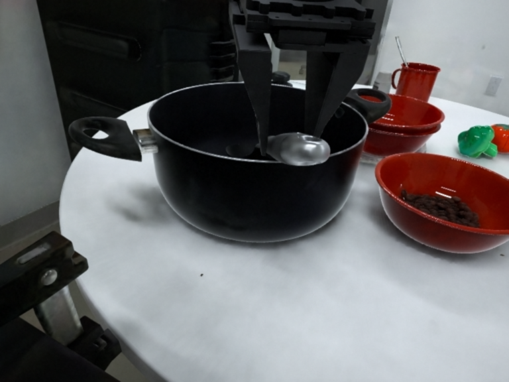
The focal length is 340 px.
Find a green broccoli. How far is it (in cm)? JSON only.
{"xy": [480, 137], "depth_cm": 53.9}
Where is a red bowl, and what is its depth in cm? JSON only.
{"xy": [426, 169], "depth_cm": 43.7}
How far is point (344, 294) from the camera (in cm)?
30.3
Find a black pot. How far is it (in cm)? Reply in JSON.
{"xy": [202, 160], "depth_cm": 29.2}
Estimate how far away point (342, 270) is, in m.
0.328
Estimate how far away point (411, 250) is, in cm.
35.8
